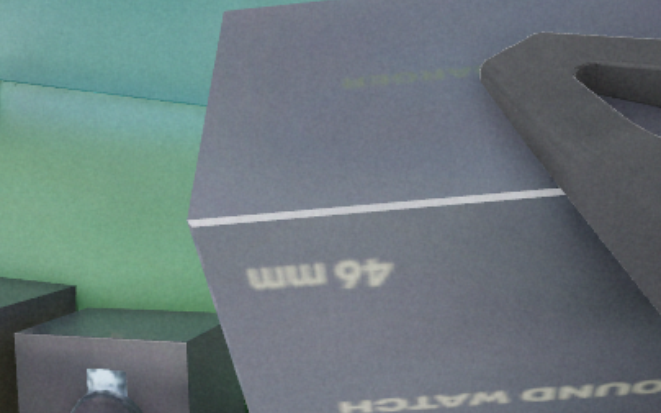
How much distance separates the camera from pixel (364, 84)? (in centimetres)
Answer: 12.7 centimeters
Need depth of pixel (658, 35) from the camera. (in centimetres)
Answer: 12.8 centimeters
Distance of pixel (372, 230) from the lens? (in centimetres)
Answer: 10.8 centimeters
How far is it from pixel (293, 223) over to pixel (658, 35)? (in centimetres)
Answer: 7.2 centimeters
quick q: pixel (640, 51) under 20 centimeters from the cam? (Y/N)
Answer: Y
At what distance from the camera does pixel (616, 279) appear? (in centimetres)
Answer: 11.6 centimeters
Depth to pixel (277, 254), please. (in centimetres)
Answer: 11.1 centimeters
